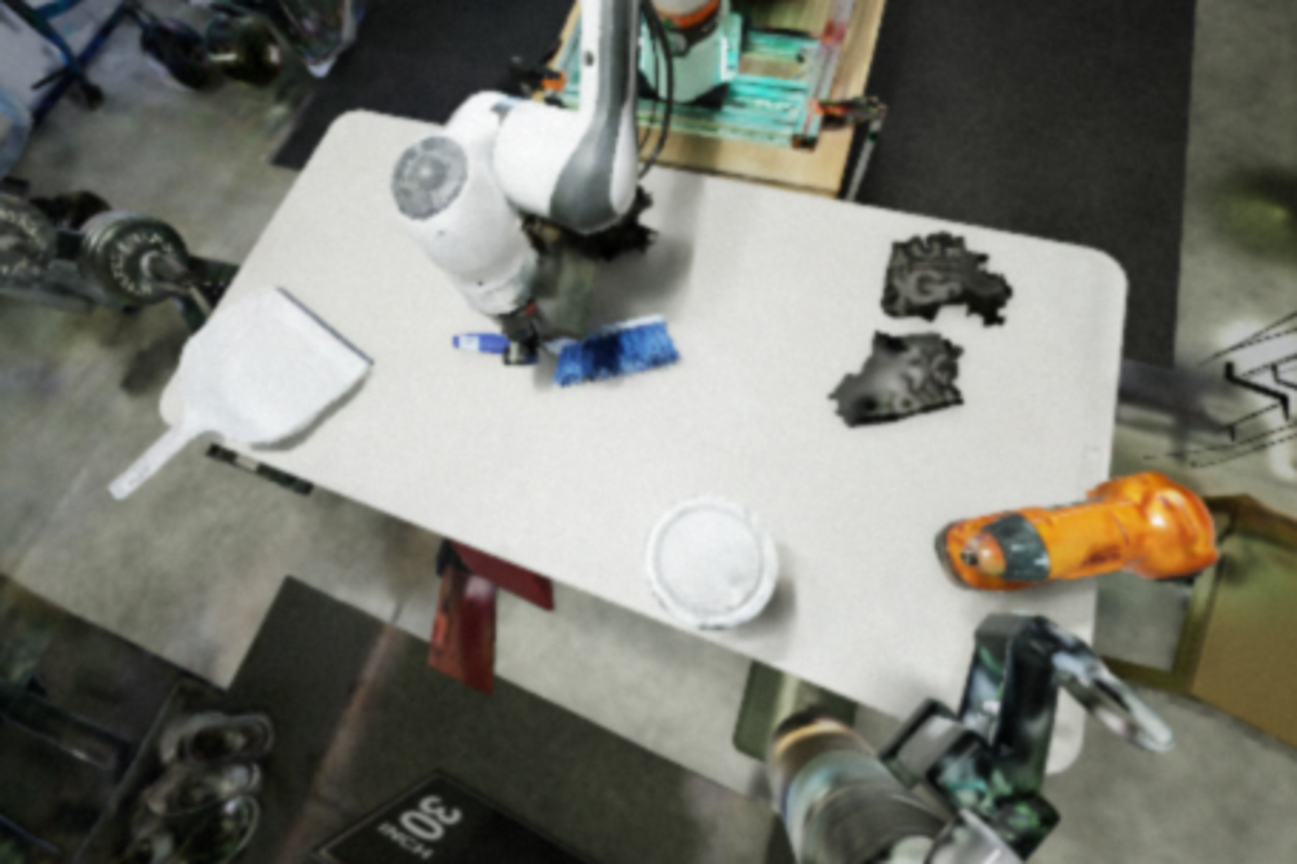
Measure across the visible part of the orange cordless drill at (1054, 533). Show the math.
True span ≈ 24.7 cm
Opposite edges: (935, 541), (1213, 523)
Apparent span = √((1213 − 935)² + (541 − 523)²) = 279 px
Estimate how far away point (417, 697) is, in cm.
148.2
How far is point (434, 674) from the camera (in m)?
1.495
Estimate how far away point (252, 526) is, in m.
1.733
